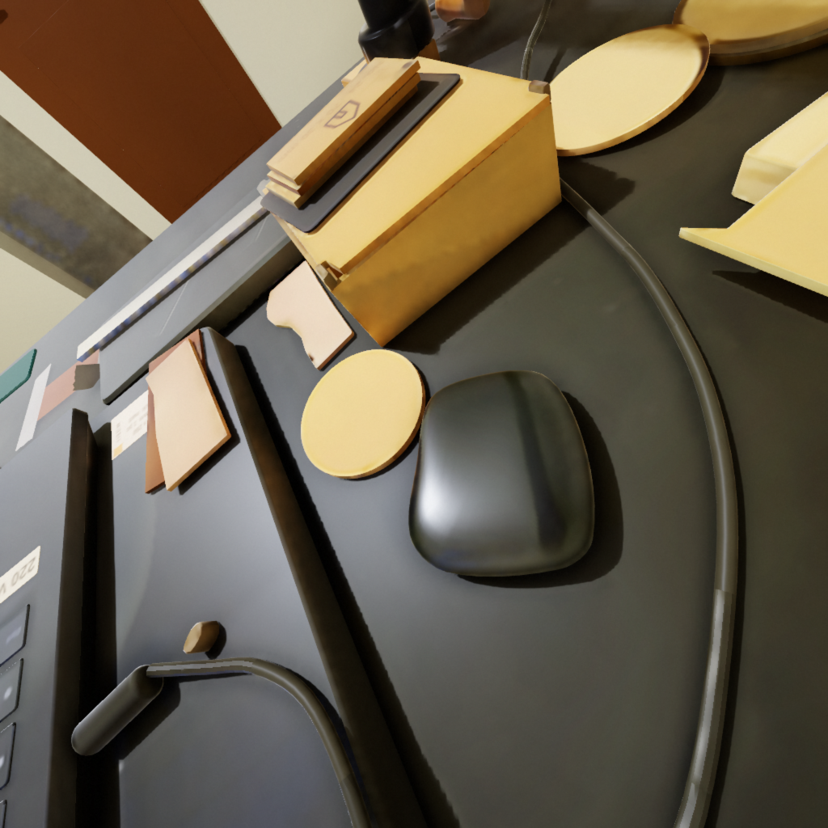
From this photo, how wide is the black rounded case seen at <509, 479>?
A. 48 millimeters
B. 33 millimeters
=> A
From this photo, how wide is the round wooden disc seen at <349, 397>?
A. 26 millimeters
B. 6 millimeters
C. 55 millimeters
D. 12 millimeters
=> C
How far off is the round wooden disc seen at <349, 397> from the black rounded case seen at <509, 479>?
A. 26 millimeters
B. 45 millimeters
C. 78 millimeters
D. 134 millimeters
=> C
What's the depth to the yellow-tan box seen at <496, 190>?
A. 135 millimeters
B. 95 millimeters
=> A
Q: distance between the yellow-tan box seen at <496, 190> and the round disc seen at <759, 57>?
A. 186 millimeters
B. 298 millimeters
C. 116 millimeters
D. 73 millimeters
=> C
